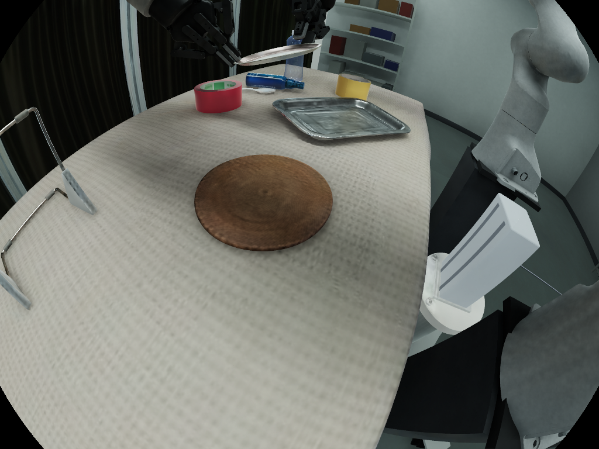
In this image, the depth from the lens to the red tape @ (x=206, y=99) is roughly 384 millimetres.
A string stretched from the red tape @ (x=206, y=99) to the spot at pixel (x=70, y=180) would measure 294 millimetres.
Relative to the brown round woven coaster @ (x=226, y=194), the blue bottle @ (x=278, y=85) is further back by 275 millimetres.
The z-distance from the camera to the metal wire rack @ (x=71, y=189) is 183 millimetres.
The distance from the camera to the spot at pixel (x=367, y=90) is 539 millimetres.
